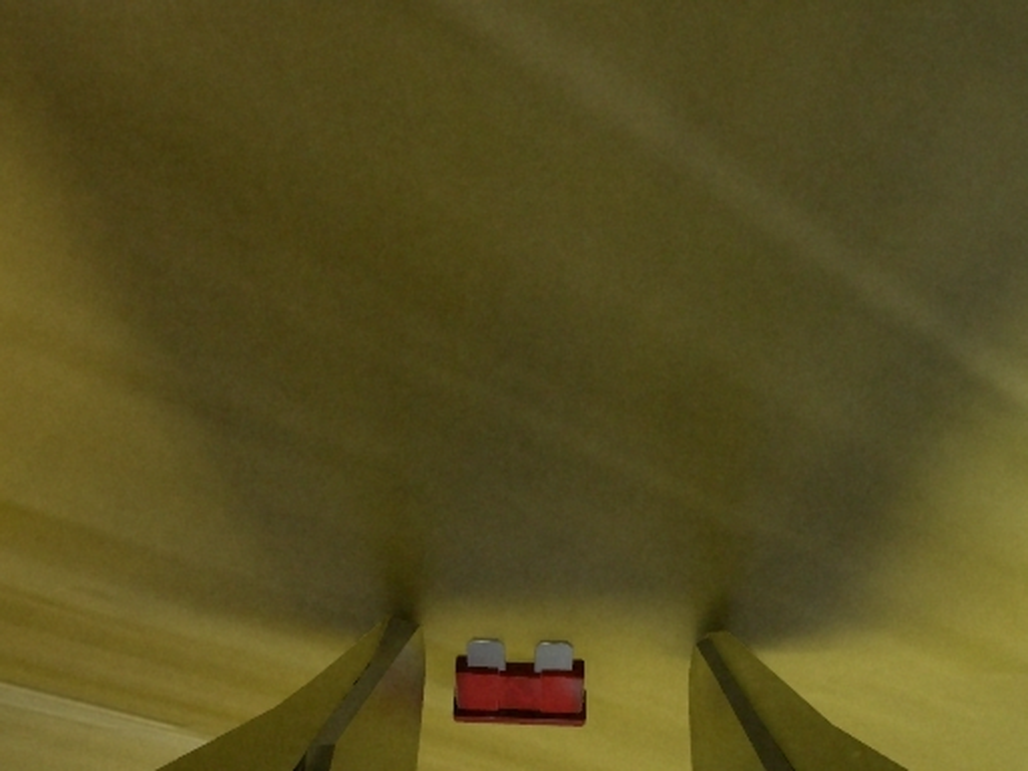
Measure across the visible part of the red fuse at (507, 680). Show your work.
Real size ≈ 1.8 cm
Edge pixels: (455, 678), (584, 685)
Size in pixels = √((584 − 455)² + (685 − 678)²) = 129 px
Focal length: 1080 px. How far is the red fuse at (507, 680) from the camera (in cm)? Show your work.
Depth = focal length × real size ÷ size in pixels = 1080 × 1.8 ÷ 129 = 15.1 cm
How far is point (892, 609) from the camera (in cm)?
13.4
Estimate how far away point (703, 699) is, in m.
0.131
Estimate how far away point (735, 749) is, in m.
0.107
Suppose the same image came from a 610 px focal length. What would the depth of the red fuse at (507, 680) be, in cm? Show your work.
Depth = focal length × real size ÷ size in pixels = 610 × 1.8 ÷ 129 = 8.5 cm
